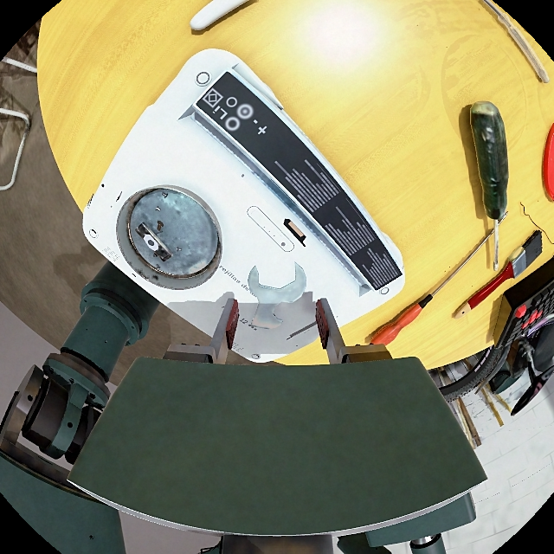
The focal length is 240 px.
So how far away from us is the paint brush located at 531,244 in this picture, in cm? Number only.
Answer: 19.1
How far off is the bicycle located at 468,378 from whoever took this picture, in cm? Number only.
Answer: 62.0
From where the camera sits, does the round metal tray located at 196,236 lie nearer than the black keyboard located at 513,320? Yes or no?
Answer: Yes.
